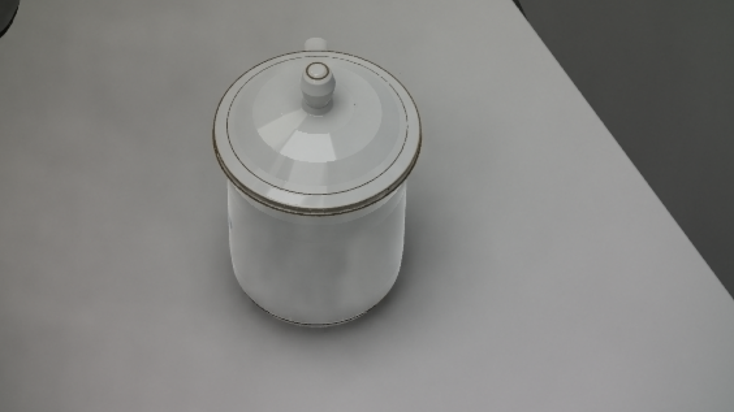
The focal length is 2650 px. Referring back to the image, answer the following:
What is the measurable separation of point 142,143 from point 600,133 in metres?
0.222

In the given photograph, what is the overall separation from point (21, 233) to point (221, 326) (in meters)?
0.109

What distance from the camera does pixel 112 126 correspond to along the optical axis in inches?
50.55

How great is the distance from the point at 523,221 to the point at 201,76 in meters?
0.180

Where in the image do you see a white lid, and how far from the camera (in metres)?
[303, 143], 1.132 metres

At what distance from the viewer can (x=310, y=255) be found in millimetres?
1160

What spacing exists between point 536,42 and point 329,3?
106 millimetres

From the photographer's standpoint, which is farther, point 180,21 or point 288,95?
point 180,21

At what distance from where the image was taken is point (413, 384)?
119.3cm

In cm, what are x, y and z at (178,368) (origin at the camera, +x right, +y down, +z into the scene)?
(-8.5, 7.4, 119.6)

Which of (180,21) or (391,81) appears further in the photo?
(180,21)

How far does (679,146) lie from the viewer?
201.1 centimetres

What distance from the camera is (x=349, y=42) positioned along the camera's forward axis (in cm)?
132.1

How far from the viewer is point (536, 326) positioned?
3.984ft

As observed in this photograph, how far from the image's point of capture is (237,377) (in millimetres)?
1194

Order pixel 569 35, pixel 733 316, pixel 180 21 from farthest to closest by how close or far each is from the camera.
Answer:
pixel 569 35 > pixel 180 21 > pixel 733 316

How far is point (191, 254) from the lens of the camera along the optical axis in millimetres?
1237

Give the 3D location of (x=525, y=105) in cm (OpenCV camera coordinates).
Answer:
(7.7, -4.9, 129.7)
